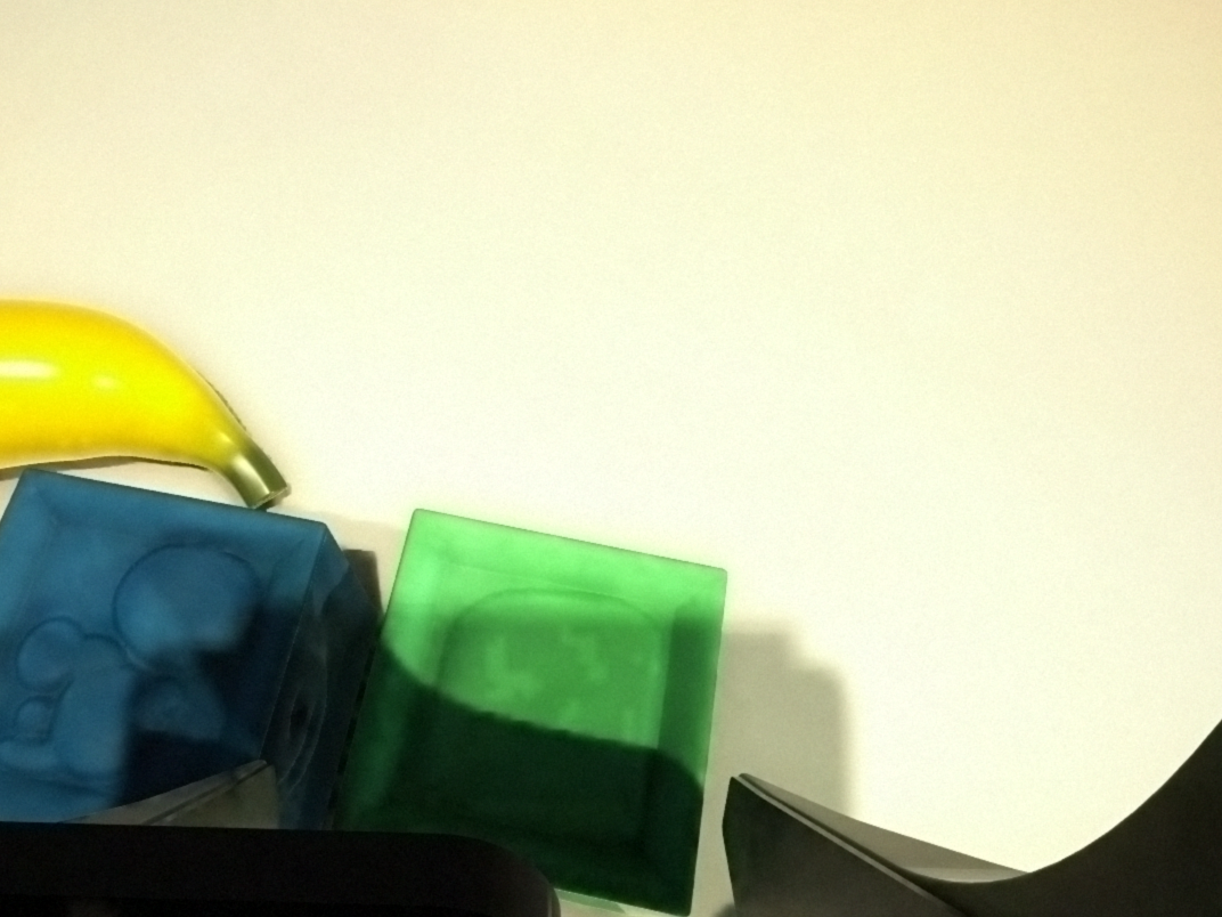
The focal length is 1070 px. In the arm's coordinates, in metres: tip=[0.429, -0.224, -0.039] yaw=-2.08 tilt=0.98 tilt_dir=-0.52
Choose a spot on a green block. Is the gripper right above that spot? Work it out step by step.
Green block: pixel (503, 728)
Spot straight below the gripper: (500, 798)
Offset right in the picture: about 0.000 m
Offset up in the picture: about 0.010 m
Picture right, in the arm's axes = (cos(yaw), sin(yaw)) = (cos(-2.08), sin(-2.08)) = (-0.487, -0.873)
Picture up, in the arm's axes = (-sin(yaw), cos(yaw)) = (0.873, -0.487)
Move = offset right * picture right + offset up * picture up = 0.000 * (-0.487, -0.873) + 0.010 * (0.873, -0.487) = (0.009, -0.005) m
New position = tip + move = (0.429, -0.224) + (0.009, -0.005) = (0.438, -0.229) m
Length of the move = sqrt(0.009^2 + (-0.005)^2) = 0.010 m
Lined up (within 0.02 m)? 0.010 < 0.02, so yes
